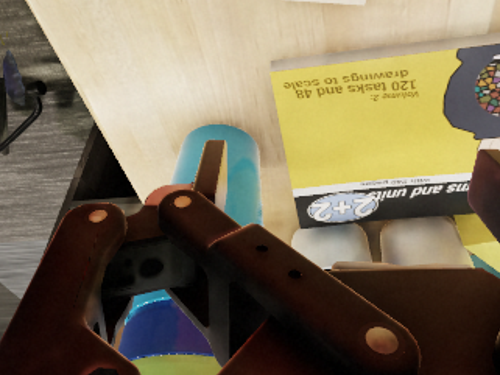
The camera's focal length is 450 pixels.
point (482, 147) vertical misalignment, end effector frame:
7.7 centimetres down
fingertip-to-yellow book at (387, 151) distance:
20.2 centimetres
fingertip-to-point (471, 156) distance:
23.6 centimetres
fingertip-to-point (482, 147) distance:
23.2 centimetres
